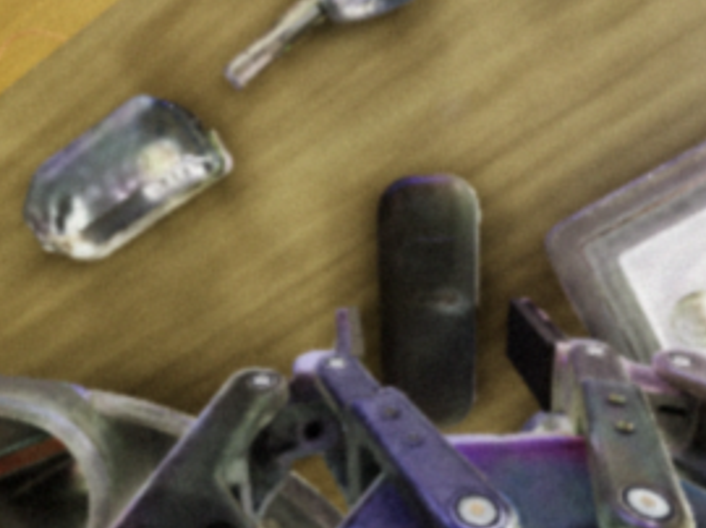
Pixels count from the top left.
Input: Longest visible extent of the small shiny oblong block, in millimetres?
Output: 70 millimeters end to end.
Input: Depth reading at the small shiny oblong block, in millimetres?
Output: Somewhere near 159 millimeters.
